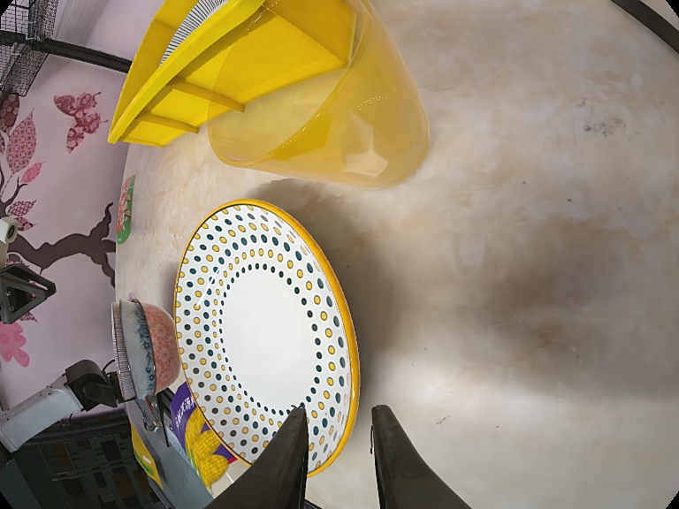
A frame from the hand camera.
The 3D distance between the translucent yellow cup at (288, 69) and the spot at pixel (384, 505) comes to 19.1 cm.
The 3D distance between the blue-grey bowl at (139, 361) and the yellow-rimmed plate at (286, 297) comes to 17.8 cm.
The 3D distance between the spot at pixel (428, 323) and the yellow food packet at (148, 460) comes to 76.9 cm.
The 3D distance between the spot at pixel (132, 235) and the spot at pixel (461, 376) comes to 58.5 cm.
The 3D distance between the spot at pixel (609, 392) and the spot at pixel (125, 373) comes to 36.4 cm.
